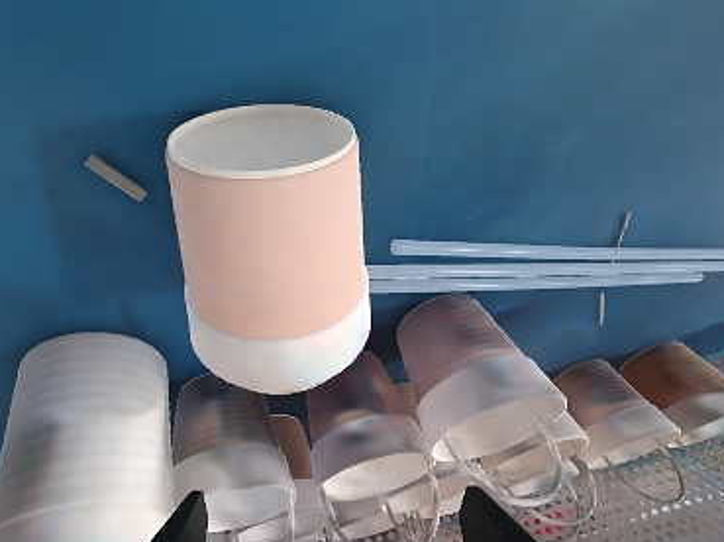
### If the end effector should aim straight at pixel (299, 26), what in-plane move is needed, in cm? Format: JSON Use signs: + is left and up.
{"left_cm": 1.0, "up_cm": 11.8}

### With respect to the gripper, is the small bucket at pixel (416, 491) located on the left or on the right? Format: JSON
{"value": "right"}

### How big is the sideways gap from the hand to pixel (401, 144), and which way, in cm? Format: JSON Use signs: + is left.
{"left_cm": -3.0}

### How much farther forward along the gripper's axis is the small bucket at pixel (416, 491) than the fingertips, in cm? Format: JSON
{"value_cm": 13.7}

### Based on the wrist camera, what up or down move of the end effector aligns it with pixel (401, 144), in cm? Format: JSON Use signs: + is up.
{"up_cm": 8.3}

